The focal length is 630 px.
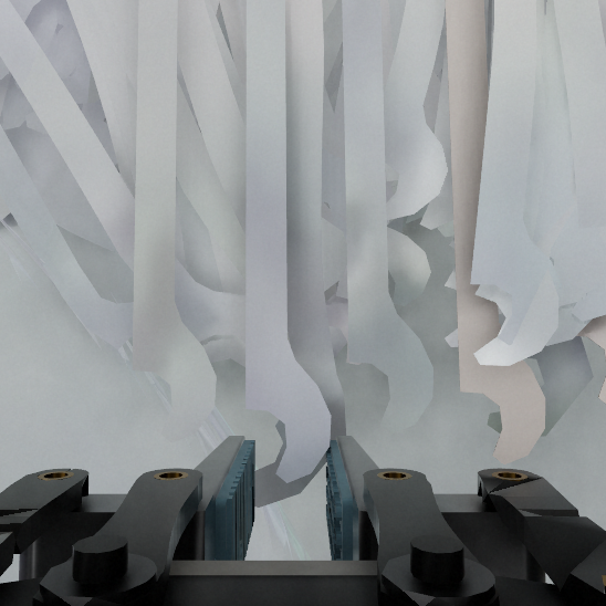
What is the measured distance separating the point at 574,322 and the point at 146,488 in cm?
12.1

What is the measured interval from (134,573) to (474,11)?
0.17 metres

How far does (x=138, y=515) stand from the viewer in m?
0.09

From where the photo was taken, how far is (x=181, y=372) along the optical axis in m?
0.17

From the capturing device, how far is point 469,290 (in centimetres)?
17.4

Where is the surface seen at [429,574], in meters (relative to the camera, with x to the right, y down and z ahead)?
(0.013, 0.027, 0.064)

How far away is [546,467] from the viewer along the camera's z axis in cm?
26.1

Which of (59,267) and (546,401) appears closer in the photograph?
(546,401)

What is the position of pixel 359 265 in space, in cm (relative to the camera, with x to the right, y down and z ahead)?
(1.6, -1.0, 17.4)

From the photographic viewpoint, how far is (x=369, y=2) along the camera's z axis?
180 millimetres

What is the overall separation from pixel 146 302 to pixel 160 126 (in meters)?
0.05

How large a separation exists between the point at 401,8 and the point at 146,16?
0.08 meters

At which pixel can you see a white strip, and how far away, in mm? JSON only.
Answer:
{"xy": [367, 210], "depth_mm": 176}

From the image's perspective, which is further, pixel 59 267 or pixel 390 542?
pixel 59 267

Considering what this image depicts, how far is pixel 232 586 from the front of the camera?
7.7 centimetres

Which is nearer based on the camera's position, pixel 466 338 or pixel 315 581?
pixel 315 581

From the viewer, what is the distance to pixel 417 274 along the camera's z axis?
0.20 meters

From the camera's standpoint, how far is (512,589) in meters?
0.08
